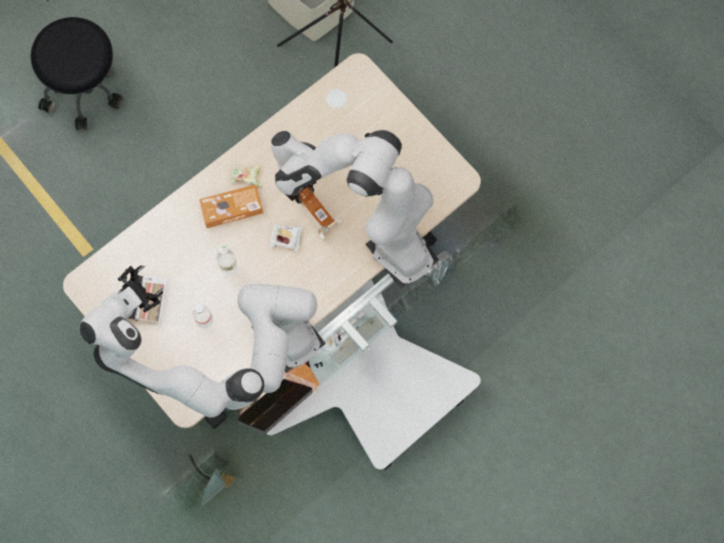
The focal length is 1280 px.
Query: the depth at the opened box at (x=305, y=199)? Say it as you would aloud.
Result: Four hundred forty-nine centimetres.
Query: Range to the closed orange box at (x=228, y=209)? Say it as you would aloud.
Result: Four hundred fifty-two centimetres.
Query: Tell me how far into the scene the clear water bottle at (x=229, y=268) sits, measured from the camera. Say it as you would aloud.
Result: Four hundred forty-two centimetres.
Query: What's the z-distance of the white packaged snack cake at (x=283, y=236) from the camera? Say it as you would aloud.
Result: Four hundred fifty-two centimetres.
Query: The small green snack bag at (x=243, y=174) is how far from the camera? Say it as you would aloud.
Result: Four hundred fifty-eight centimetres.
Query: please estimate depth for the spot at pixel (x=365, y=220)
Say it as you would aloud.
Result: Four hundred fifty-eight centimetres.
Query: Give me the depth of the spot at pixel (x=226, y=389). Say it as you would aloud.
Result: Three hundred eighty-eight centimetres.
